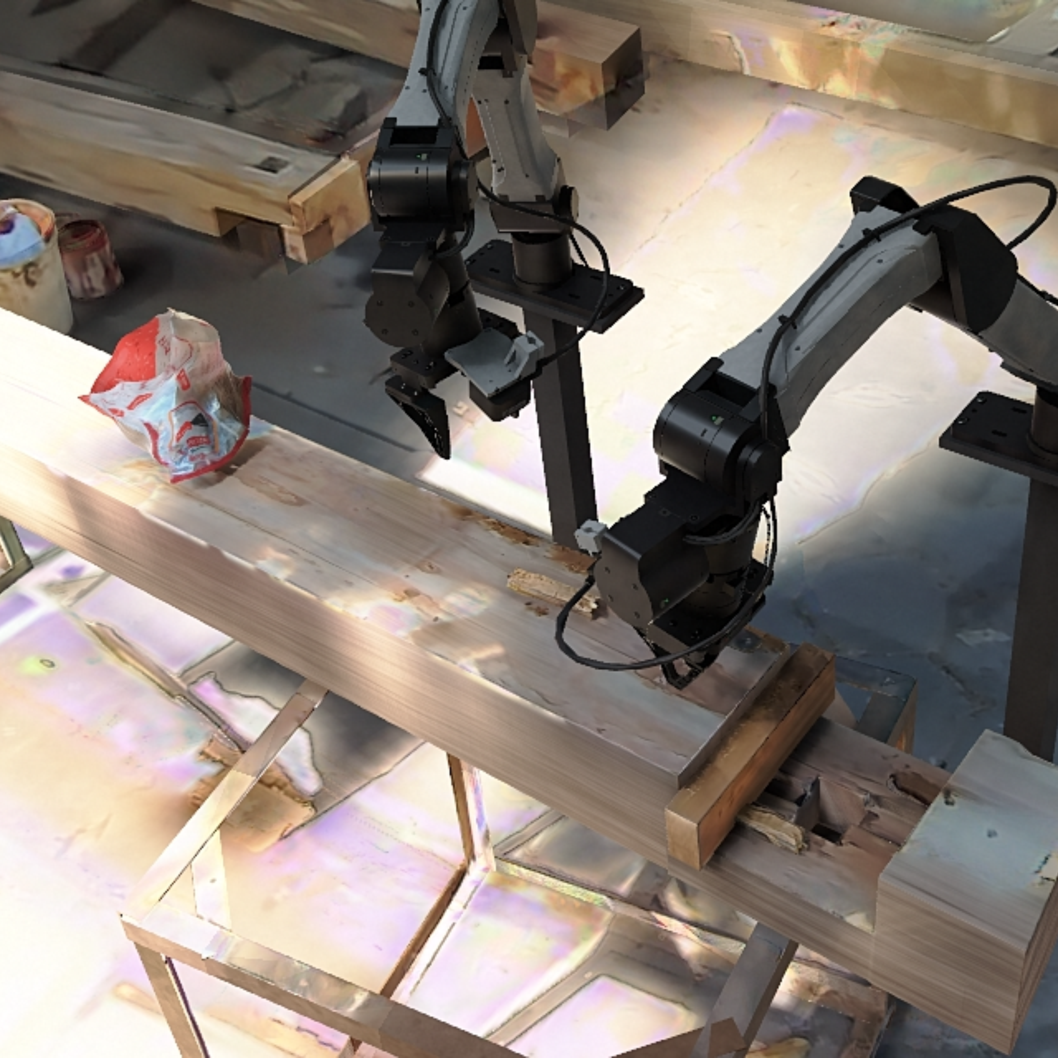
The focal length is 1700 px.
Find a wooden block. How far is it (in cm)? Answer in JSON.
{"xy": [782, 708], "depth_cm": 140.3}
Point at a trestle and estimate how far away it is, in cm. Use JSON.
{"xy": [9, 554], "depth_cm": 265.1}
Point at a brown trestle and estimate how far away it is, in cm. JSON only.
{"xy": [212, 934], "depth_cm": 145.0}
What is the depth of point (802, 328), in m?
1.173
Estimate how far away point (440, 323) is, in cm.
145.9
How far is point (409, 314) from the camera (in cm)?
137.7
